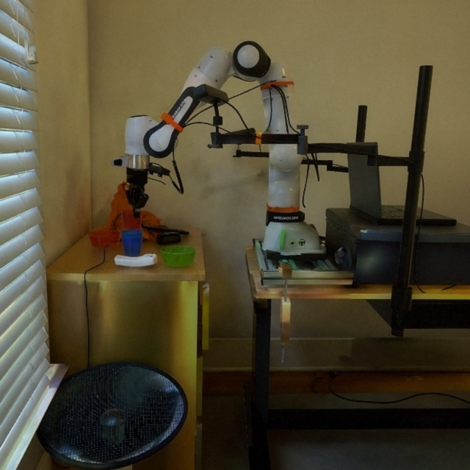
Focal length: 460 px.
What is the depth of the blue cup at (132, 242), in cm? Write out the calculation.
True span ~ 6.4 cm
Edge pixels: (122, 242), (141, 242)
Apparent span = 141 - 122 = 19 px
Depth = focal length * true span / apparent span = 460 * 6.4 / 19 = 154.9 cm
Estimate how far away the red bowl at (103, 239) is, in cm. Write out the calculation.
True span ~ 11.0 cm
Edge pixels: (89, 240), (120, 237)
Apparent span = sqrt((120 - 89)**2 + (240 - 237)**2) = 31 px
Depth = focal length * true span / apparent span = 460 * 11.0 / 31 = 163.2 cm
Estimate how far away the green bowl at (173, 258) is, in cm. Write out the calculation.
True span ~ 10.7 cm
Edge pixels: (161, 255), (195, 255)
Apparent span = 195 - 161 = 34 px
Depth = focal length * true span / apparent span = 460 * 10.7 / 34 = 144.8 cm
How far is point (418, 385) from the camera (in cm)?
231.0
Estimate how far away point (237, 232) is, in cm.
226.3
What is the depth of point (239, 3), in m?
2.061
